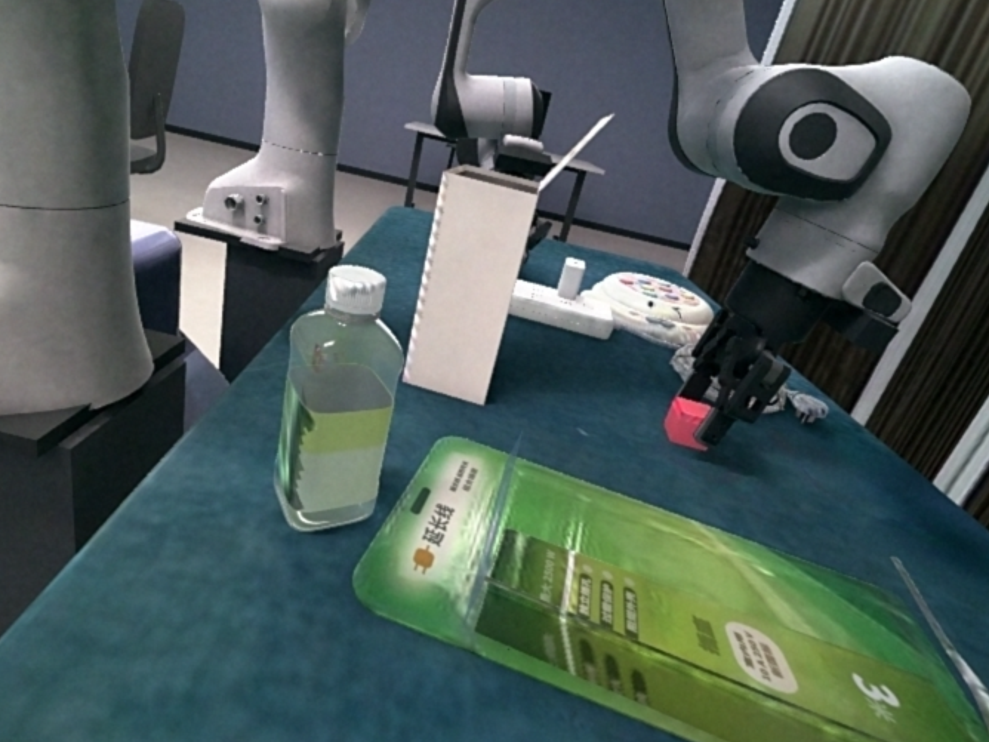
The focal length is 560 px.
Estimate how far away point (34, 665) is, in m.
0.243
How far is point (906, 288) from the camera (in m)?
1.298
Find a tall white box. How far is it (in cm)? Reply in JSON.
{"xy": [468, 215], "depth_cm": 48.1}
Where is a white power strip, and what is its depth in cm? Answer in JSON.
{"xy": [594, 314], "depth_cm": 78.8}
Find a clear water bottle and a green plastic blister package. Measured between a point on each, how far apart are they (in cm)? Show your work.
Clear water bottle: at (322, 408), depth ≈ 30.8 cm
Green plastic blister package: at (770, 596), depth ≈ 32.3 cm
Offset in the image plane ≈ 27.8 cm
Depth offset = 32.3 - 30.8 = 1.5 cm
Distance = sqrt(offset in the image plane^2 + depth offset^2) = sqrt(27.8^2 + 1.5^2) = 27.8 cm
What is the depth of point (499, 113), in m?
0.893
